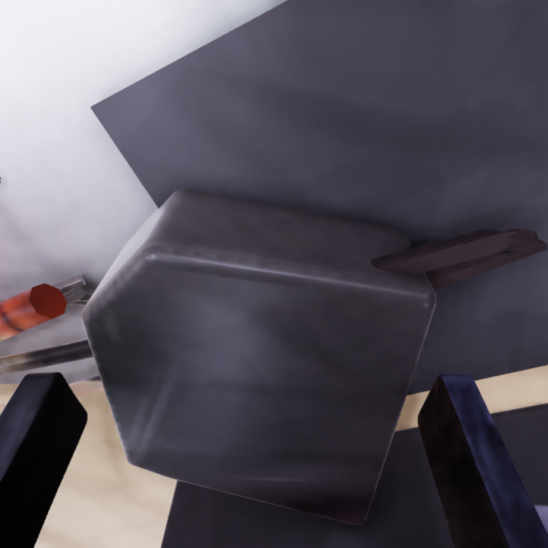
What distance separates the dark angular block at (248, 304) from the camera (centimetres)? 6.8 cm.
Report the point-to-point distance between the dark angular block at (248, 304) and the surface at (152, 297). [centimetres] 1.8 cm.
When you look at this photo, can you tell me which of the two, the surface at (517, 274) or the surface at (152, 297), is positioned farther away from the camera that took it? The surface at (517, 274).
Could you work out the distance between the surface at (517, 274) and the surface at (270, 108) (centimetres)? 7.6 cm.
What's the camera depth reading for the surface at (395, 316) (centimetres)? 6.9 cm.
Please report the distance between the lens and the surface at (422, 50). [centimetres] 6.4 cm.
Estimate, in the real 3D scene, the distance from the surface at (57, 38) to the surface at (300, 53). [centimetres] 4.9 cm.
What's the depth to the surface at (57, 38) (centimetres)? 7.2 cm.
